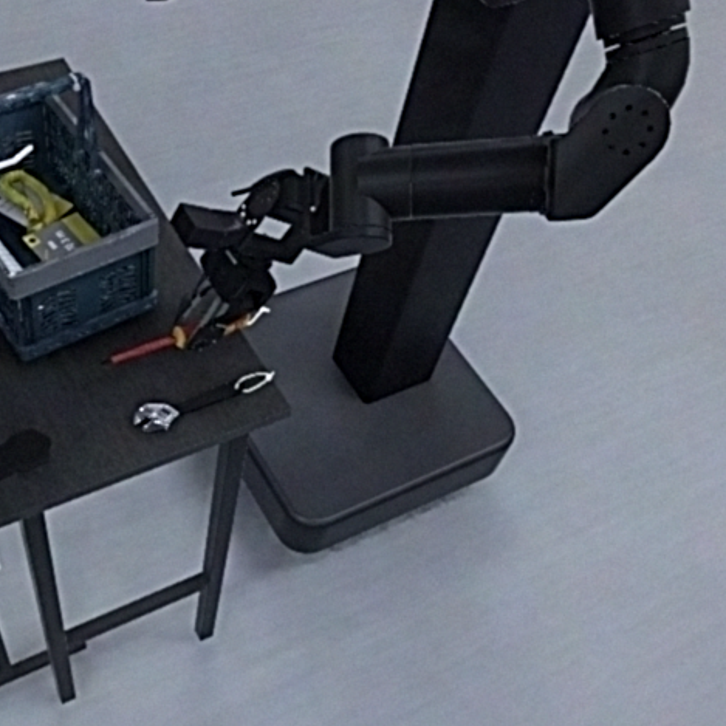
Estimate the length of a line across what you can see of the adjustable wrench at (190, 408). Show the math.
Physical span ~ 14.1 cm
Endpoints: (134, 424), (241, 394)
Apparent span = sqrt((241 - 134)**2 + (424 - 394)**2) = 111 px
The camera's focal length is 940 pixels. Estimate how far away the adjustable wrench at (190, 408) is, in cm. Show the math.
Distance = focal length * physical span / apparent span = 940 * 14.1 / 111 = 119.4 cm
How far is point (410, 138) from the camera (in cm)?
152.3
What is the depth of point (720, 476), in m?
2.261
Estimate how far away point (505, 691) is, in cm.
192.2
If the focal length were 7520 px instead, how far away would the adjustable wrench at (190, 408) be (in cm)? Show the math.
Distance = focal length * physical span / apparent span = 7520 * 14.1 / 111 = 955.2 cm
